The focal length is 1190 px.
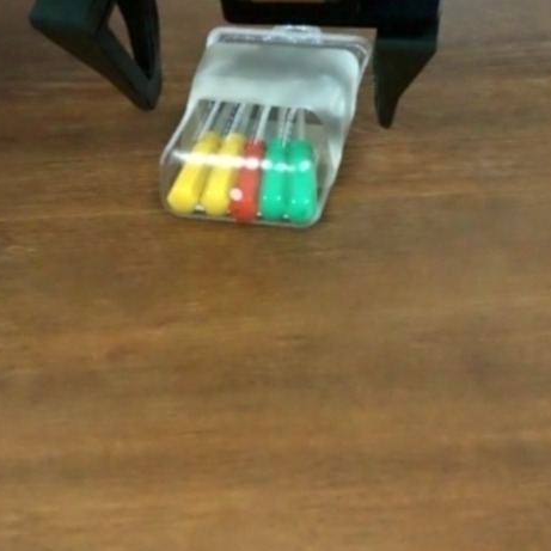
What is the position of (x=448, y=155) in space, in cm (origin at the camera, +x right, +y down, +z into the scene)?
(7.0, -4.9, 47.9)

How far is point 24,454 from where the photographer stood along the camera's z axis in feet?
1.141

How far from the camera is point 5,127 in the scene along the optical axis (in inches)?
20.04

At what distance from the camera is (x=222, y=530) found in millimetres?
321

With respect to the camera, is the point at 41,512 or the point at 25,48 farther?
the point at 25,48

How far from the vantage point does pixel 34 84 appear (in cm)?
54.2

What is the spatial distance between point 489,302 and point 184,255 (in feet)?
0.361

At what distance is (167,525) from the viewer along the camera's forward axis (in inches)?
12.74

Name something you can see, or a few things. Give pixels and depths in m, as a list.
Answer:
- clear pack (293, 81): 0.459 m

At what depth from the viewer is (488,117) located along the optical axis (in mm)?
504

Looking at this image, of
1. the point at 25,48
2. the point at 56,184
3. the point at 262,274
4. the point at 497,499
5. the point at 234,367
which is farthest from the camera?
the point at 25,48

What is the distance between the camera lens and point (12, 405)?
1.198 ft

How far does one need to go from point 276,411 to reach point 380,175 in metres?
0.142

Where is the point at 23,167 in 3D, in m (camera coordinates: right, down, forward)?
(-0.101, -0.043, 0.481)

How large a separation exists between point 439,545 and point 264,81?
212 mm

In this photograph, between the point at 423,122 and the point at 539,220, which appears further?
the point at 423,122

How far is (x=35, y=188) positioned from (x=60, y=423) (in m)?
0.138

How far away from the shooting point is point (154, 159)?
1.585 ft
